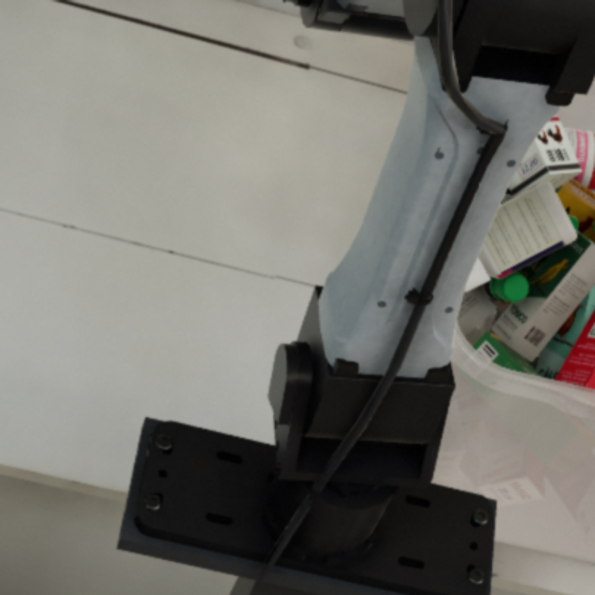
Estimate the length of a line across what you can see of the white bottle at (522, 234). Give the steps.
True span: about 4.5 cm
Endpoints: (505, 202), (536, 260)
Span in pixels = sqrt((536 - 505)^2 + (260 - 202)^2) = 66 px
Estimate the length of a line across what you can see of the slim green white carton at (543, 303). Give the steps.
True span: about 9.2 cm
Endpoints: (509, 347), (593, 243)
Span in pixels = sqrt((593 - 509)^2 + (347 - 243)^2) = 134 px
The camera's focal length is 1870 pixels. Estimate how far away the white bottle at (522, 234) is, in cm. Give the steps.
Depth = focal length * true span / span in pixels = 1870 * 4.5 / 66 = 127.5 cm
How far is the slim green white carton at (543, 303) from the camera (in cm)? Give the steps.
Depth = focal length * true span / span in pixels = 1870 * 9.2 / 134 = 128.4 cm
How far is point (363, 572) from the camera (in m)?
1.025
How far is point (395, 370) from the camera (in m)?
0.910
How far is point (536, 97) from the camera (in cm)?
79.8
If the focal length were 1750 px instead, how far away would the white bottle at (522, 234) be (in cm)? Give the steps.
Depth = focal length * true span / span in pixels = 1750 * 4.5 / 66 = 119.3 cm
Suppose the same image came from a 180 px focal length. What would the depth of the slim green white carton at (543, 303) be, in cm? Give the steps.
Depth = focal length * true span / span in pixels = 180 * 9.2 / 134 = 12.4 cm
